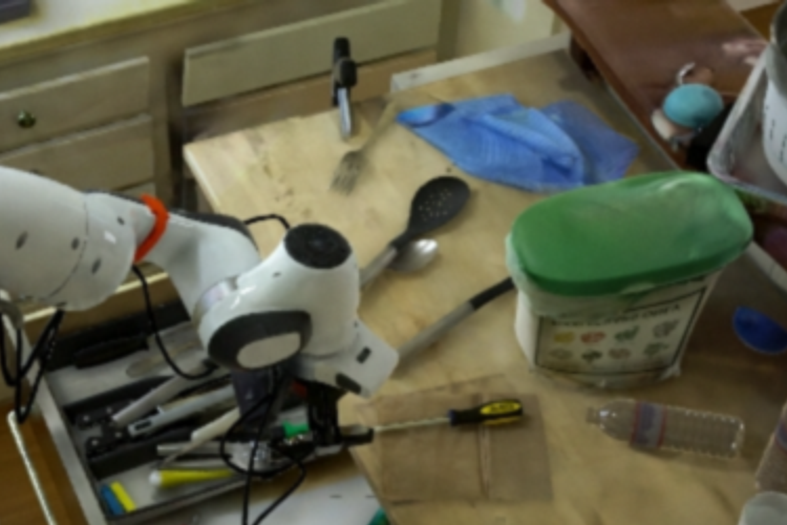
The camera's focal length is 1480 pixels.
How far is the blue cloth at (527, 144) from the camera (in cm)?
223.7
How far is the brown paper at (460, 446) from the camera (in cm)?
187.6
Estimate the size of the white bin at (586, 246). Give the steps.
True size ≈ 27.7 cm
Opposite edges: (620, 178), (647, 384)
Size in pixels = √((647 - 620)² + (384 - 178)²) = 208 px
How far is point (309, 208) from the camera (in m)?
2.137
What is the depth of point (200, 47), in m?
2.559
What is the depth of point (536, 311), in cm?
182.5
